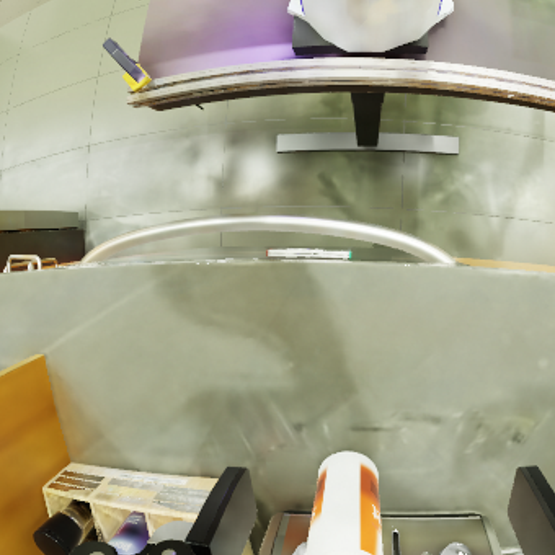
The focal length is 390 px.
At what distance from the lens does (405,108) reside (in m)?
1.160

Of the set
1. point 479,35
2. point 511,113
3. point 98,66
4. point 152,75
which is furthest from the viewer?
point 98,66

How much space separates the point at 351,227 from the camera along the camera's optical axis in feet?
1.589

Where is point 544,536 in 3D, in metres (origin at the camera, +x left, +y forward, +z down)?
(-0.065, 0.065, 0.065)

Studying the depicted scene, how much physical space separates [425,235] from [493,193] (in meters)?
0.281

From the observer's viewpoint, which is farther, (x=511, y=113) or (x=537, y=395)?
(x=511, y=113)

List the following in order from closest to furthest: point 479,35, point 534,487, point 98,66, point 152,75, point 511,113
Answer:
point 534,487 < point 479,35 < point 152,75 < point 511,113 < point 98,66

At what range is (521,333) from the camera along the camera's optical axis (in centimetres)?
37.3

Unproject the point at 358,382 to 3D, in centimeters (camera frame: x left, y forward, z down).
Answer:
(-9.0, 42.0, 11.9)

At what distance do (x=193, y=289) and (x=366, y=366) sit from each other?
21.8 cm

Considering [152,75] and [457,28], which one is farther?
[152,75]

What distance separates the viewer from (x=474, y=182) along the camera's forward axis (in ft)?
3.723

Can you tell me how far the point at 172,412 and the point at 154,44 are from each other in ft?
1.593

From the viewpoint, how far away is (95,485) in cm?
46.4

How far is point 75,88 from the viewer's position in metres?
1.418

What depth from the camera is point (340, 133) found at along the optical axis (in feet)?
3.852

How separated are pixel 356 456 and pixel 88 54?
5.918ft

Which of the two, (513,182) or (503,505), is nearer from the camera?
(503,505)

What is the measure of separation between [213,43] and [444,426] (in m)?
0.557

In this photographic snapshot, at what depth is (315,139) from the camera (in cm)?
119.4

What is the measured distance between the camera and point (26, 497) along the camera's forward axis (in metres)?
0.422

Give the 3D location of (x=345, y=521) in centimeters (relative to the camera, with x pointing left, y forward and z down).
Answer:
(-5.3, 30.5, 22.5)

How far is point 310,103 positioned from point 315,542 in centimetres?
124.7
